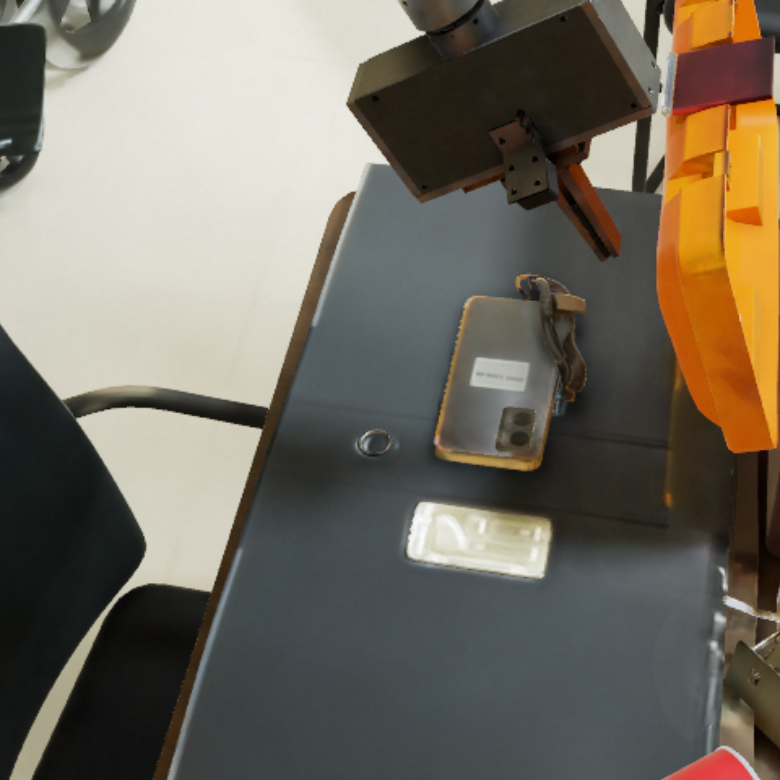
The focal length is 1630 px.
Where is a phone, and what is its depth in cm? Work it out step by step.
Location: (489, 431)
Edge pixels: (453, 358), (581, 388)
Span in pixels = √((581 - 453)² + (388 - 358)²) = 131 px
Actual span ≈ 10.2 cm
Distance from the camera = focal length × actual span / span in pixels = 1630 × 10.2 / 131 = 126.9 cm
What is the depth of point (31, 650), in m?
1.39
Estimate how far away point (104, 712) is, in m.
1.43
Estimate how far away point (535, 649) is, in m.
1.07
